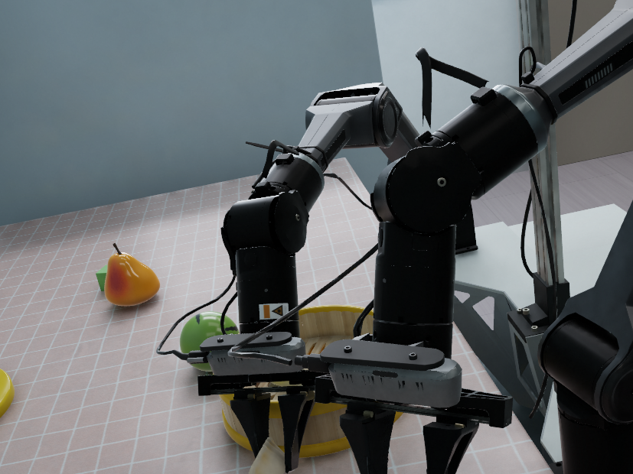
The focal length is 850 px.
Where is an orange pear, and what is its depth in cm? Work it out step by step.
Pixel: (135, 277)
Edges: (107, 268), (149, 299)
Size in pixels = √((149 − 107)² + (299 − 268)²) = 52 px
Actual size ≈ 7.8 cm
Depth = focal length × actual size ÷ size in pixels = 850 × 7.8 ÷ 52 = 127.5 cm
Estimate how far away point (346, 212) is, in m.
1.51
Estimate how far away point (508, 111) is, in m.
0.58
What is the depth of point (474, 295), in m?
1.18
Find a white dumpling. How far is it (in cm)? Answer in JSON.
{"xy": [261, 472], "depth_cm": 76.9}
